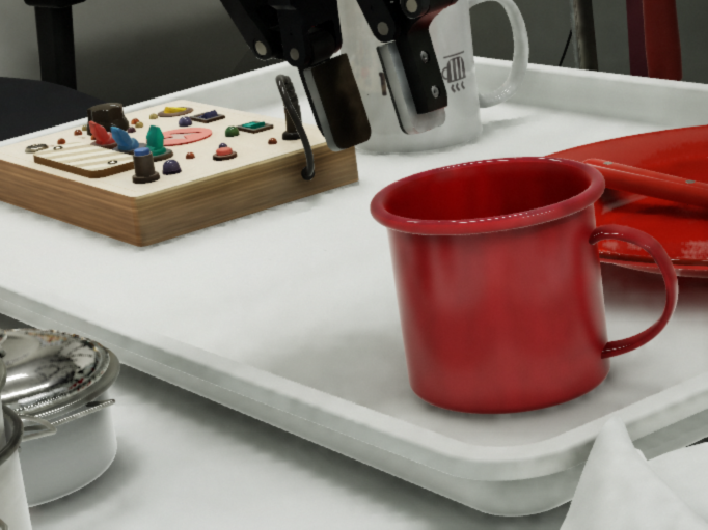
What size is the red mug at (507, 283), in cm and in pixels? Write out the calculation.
Physical span ~ 10.3 cm
Endpoints: (398, 309), (663, 248)
Span in the image = sqrt((663 - 398)**2 + (309 - 248)**2) = 272 px
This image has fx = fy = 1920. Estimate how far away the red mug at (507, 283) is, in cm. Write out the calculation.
Distance = focal length * physical span / span in the image = 1920 * 10.3 / 272 = 72.7 cm
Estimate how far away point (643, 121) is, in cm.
114.4
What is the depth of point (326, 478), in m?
0.717
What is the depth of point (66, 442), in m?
0.730
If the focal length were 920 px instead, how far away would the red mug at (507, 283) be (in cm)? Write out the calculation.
Distance = focal length * physical span / span in the image = 920 * 10.3 / 272 = 34.8 cm
